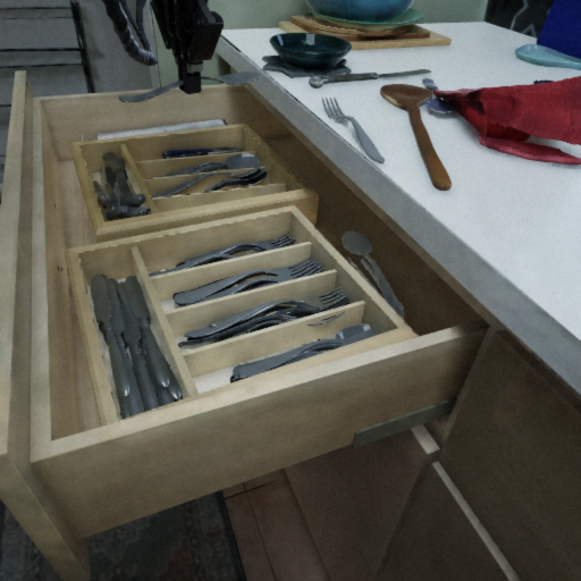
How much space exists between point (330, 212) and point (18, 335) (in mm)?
558

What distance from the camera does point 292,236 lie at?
700 mm

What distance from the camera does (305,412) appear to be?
1.341 feet

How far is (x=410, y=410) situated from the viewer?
1.579ft

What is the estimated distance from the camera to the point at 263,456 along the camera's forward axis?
0.427 metres

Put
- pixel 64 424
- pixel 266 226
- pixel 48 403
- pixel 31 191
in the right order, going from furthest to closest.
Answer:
pixel 266 226 > pixel 31 191 > pixel 64 424 > pixel 48 403

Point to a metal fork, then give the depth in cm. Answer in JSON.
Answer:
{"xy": [371, 152], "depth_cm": 49.8}

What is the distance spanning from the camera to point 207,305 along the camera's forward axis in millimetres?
541

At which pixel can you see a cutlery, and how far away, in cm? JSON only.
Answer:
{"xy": [116, 316], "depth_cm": 54.1}

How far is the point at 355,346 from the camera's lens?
1.582ft

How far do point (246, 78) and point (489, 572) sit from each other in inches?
25.33

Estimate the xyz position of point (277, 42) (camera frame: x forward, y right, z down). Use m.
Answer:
(0.750, -0.021, -0.393)

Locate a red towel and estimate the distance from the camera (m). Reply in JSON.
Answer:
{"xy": [556, 107], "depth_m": 0.485}

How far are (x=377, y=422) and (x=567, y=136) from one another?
13.67 inches

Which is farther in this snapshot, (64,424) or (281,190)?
(281,190)

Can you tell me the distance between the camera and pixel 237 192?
2.507 ft

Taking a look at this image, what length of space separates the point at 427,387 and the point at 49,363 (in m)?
0.342

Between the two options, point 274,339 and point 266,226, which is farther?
point 266,226

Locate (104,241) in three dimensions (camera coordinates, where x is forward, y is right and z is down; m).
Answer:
(0.625, -0.245, -0.065)

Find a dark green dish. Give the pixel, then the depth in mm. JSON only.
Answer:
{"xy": [296, 48], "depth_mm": 773}

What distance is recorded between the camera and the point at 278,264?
0.646 m

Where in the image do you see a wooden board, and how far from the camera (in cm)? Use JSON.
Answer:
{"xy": [367, 44], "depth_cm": 84.8}
